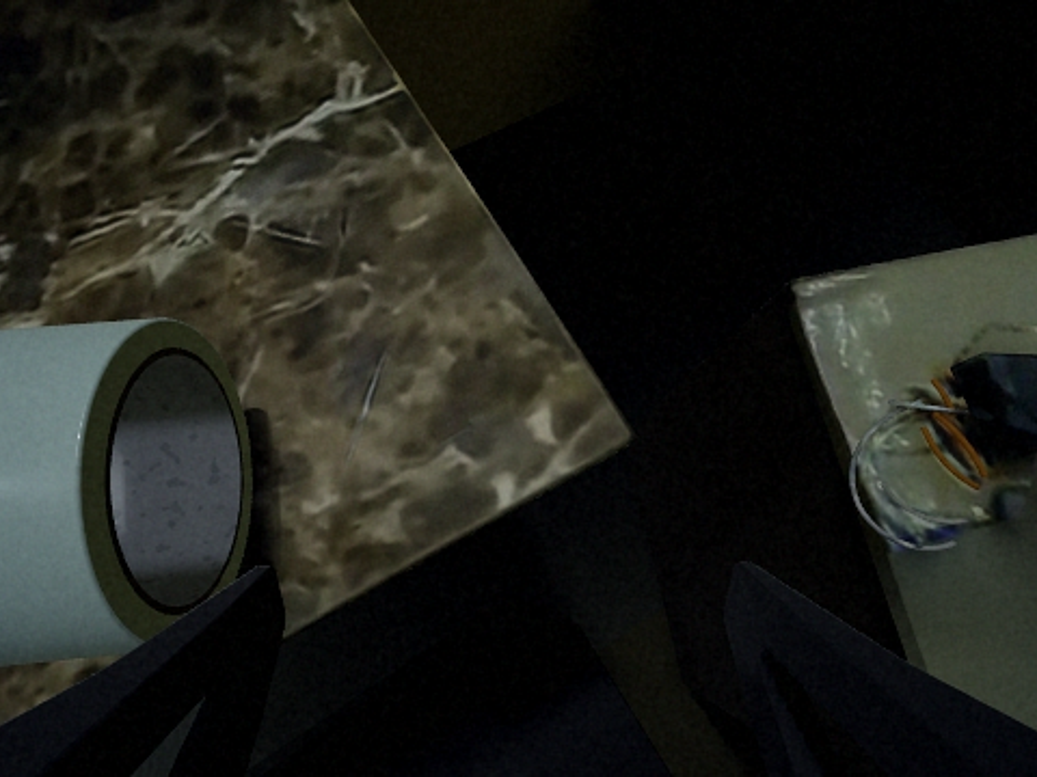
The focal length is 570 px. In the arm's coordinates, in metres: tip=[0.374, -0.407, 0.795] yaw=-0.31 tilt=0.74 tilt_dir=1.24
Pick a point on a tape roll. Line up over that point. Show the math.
Tape roll: at (115, 478)
Spot straight below the gripper: (493, 561)
Offset right in the picture ≈ -0.143 m
Offset up in the picture ≈ 0.035 m
Picture right, in the arm's axes = (cos(yaw), sin(yaw)) = (cos(-0.31), sin(-0.31)) = (0.952, -0.305)
Picture up, in the arm's axes = (-sin(yaw), cos(yaw)) = (0.305, 0.952)
Move = offset right × picture right + offset up × picture up = -0.143 × (0.952, -0.305) + 0.035 × (0.305, 0.952) = (-0.125, 0.077) m
New position = tip + move = (0.374, -0.407) + (-0.125, 0.077) = (0.249, -0.330) m
Length of the move = √((-0.125)² + 0.077²) = 0.147 m
Already lined up (within 0.02 m)? 0.147 ≥ 0.02, so no
